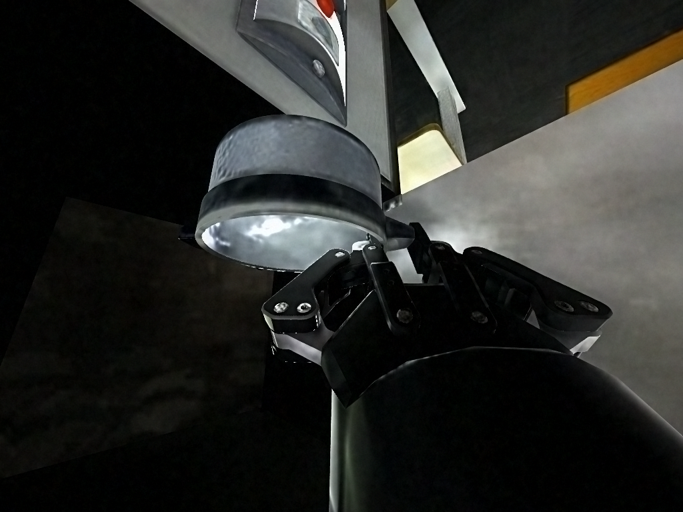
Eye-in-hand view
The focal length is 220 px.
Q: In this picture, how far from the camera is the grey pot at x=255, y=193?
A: 10.2 cm.
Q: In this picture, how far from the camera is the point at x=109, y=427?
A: 25.4 cm.
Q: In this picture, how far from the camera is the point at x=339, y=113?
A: 21.1 cm.
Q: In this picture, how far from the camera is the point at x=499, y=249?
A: 16.8 cm.
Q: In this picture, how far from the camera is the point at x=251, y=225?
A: 19.6 cm.
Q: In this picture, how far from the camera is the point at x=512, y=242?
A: 16.3 cm.
